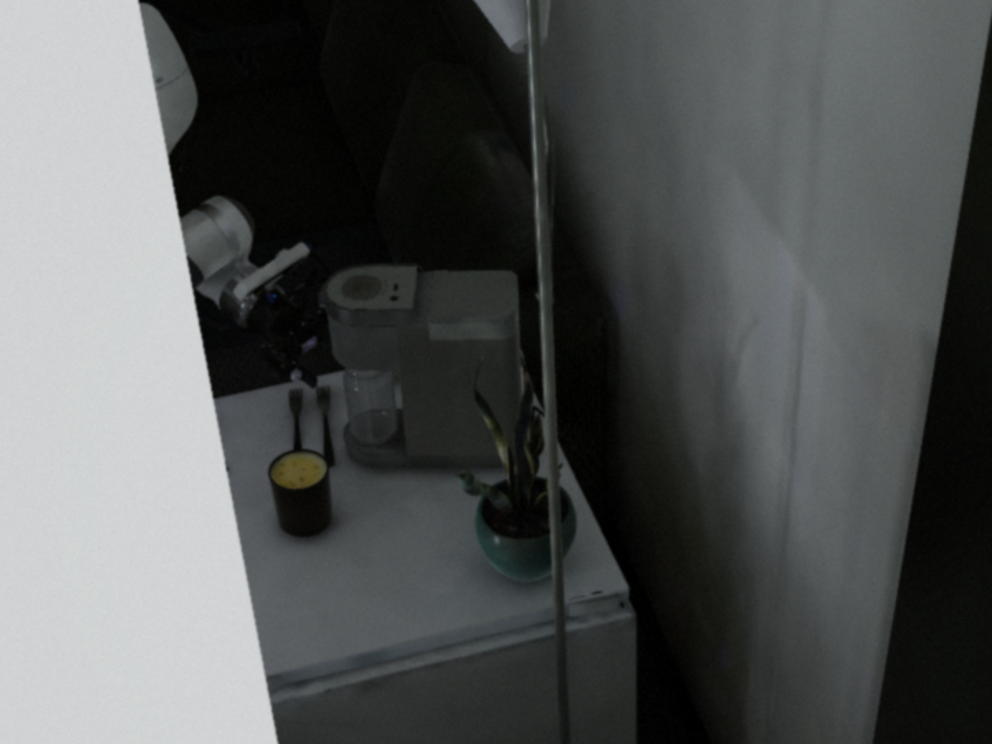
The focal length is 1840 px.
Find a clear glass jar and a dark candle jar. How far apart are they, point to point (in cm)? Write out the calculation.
Clear glass jar: at (378, 407), depth ≈ 275.1 cm
Dark candle jar: at (288, 481), depth ≈ 266.5 cm
Gap in the image plane ≈ 17.1 cm
Depth gap = 275.1 - 266.5 = 8.6 cm
Distance = √(gap in the image plane² + depth gap²) = √(17.1² + 8.6²) = 19.1 cm
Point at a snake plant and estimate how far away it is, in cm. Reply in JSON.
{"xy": [515, 531], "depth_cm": 255.3}
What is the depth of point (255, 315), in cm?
282.5
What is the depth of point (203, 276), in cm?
278.2
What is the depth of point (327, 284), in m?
2.65
